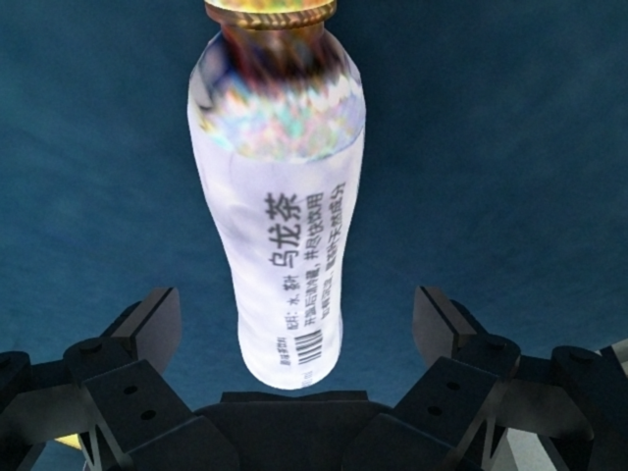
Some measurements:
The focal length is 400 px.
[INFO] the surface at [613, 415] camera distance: 7.7 cm
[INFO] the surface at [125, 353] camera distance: 9.6 cm
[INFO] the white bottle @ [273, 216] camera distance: 13.6 cm
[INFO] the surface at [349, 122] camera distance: 12.5 cm
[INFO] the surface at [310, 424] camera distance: 7.5 cm
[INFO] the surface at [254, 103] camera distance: 11.3 cm
